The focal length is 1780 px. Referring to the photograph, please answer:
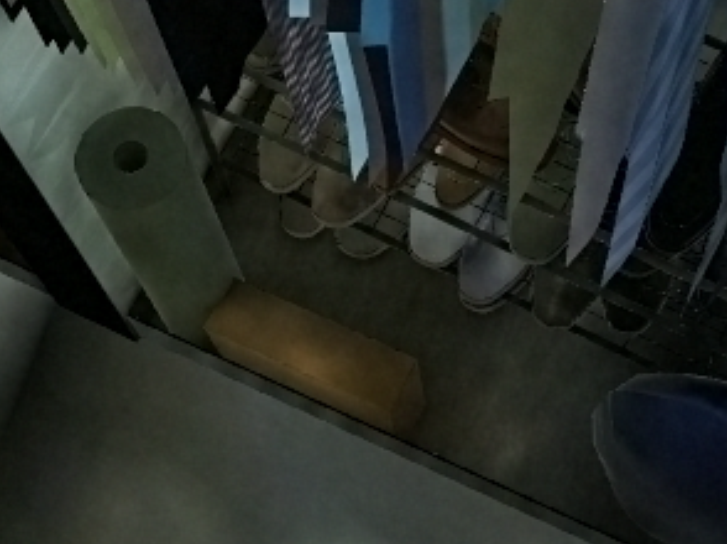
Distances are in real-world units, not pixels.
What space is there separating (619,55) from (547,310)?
117.9 cm

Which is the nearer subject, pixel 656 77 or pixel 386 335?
pixel 656 77

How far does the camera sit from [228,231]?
265.1 centimetres

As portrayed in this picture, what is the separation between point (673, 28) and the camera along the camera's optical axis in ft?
3.752

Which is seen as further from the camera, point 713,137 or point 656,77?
point 713,137

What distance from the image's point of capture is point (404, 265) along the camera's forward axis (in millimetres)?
2616

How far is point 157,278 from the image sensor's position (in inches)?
87.80

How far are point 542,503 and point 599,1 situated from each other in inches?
43.28

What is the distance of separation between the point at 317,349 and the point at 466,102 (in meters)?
0.461

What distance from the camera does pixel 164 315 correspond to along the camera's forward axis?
2412mm

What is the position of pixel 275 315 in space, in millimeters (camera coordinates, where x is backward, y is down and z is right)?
(-2358, 57, -115)

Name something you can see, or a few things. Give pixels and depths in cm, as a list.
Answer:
- carton (307, 347): 234.2 cm
- shoe rack (708, 342): 222.0 cm

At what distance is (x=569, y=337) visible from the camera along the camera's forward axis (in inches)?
100.99

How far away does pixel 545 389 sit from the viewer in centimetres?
254.3

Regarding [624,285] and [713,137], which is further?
[624,285]

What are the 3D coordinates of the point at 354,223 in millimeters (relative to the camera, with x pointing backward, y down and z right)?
(-2510, -68, -12)

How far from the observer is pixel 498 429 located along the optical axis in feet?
8.299

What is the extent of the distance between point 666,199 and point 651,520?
468mm
